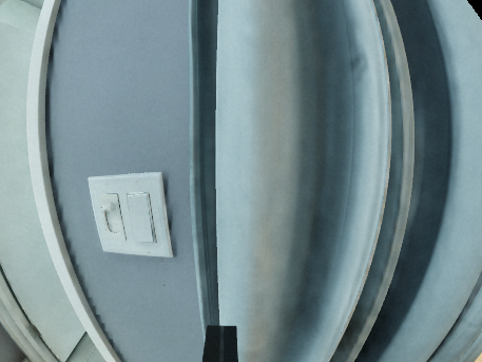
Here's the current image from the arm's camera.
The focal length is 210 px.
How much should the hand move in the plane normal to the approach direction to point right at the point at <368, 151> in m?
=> right by 0.082 / up by 0.082
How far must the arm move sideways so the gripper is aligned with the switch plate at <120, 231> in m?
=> left by 0.141
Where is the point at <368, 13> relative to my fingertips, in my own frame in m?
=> right by 0.082 / up by 0.162 / forward by 0.009
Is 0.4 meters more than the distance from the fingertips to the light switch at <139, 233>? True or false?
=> true
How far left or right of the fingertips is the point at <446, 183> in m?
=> right by 0.221
